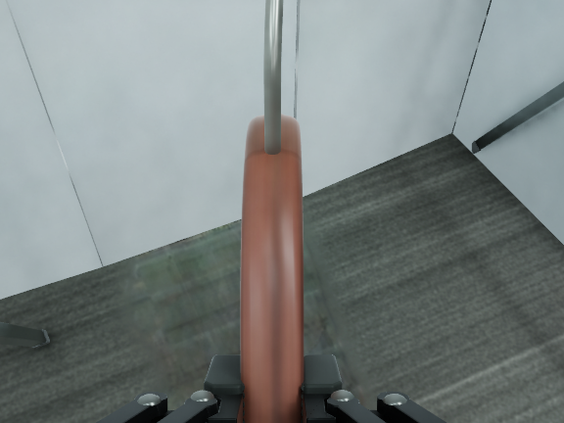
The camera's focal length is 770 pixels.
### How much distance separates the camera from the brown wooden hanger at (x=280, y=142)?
0.17 m

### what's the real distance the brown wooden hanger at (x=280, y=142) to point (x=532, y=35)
1.33 m

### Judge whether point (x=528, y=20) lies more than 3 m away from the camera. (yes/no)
no

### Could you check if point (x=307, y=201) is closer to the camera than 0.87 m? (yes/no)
no

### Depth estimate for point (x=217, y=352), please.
1.45 m

